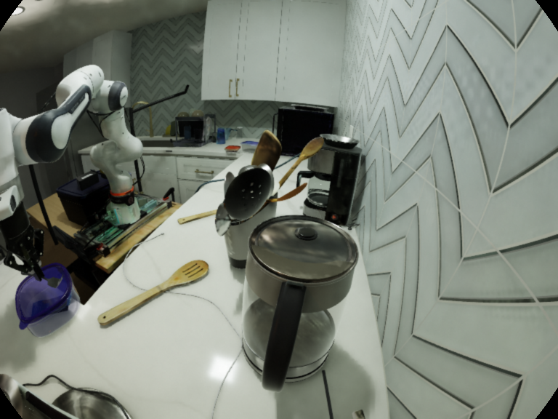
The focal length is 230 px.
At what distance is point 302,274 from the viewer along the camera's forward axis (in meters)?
0.21

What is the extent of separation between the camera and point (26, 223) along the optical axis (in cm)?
24.2

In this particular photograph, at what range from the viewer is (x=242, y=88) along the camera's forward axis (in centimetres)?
160.5

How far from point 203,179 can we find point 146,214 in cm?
71.3

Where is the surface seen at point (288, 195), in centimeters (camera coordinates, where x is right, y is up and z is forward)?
(1.7, 2.7, 43.0)

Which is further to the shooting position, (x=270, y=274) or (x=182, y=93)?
(x=182, y=93)

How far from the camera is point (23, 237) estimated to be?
24.5 cm

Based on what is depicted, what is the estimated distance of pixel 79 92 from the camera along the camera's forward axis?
0.32 m

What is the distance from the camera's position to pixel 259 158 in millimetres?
420

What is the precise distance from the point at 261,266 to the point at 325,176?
0.59 m

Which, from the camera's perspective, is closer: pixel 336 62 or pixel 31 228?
pixel 31 228

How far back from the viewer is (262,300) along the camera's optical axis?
0.750ft

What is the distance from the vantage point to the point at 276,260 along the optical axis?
22.3cm

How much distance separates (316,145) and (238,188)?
12.71 inches

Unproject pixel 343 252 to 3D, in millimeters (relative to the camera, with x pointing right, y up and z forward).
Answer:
(70, -47, 240)

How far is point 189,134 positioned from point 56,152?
5.441ft

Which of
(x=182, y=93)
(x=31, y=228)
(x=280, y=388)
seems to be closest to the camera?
(x=280, y=388)
